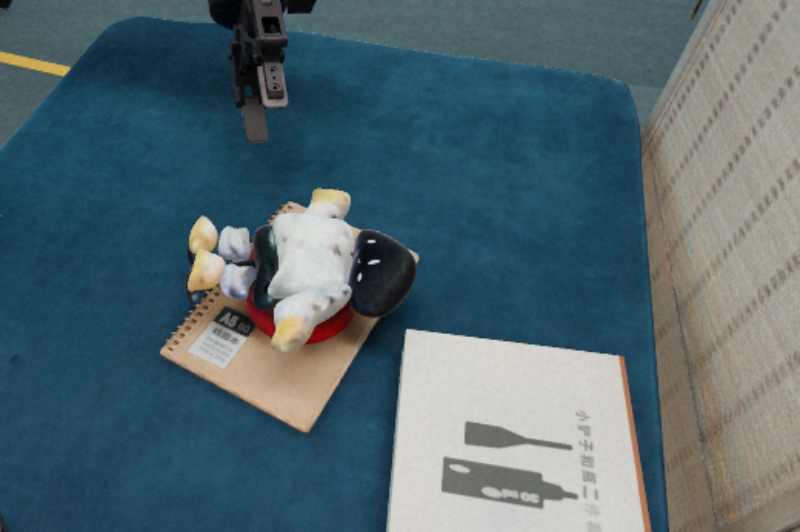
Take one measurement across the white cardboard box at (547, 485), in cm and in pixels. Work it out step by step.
Actual size ≈ 17.4 cm
Edges: (390, 472), (646, 494)
Size in pixels = √((646 − 390)² + (494 − 472)²) = 257 px
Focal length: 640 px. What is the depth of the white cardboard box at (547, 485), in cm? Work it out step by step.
Distance from the camera = focal length × actual size / size in pixels = 640 × 17.4 / 257 = 43.3 cm
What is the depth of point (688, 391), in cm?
63.6
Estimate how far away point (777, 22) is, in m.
0.536
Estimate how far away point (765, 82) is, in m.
0.547
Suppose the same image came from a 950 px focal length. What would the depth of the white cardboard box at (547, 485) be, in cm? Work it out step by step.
Distance from the camera = focal length × actual size / size in pixels = 950 × 17.4 / 257 = 64.3 cm
